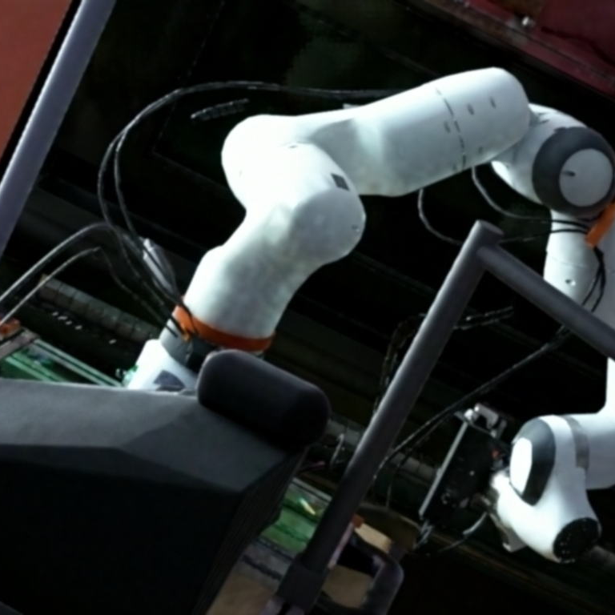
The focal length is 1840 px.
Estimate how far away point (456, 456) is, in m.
2.41
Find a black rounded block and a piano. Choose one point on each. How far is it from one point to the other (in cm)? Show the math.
Black rounded block: pixel (303, 414), depth ≈ 182.9 cm
Piano: pixel (580, 75), depth ≈ 276.3 cm
Offset in the image plane ≈ 58.6 cm
Depth offset = 276.3 − 182.9 = 93.4 cm
Distance = √(offset in the image plane² + depth offset²) = √(58.6² + 93.4²) = 110.3 cm
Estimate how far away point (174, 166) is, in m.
2.80
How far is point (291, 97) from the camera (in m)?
2.77
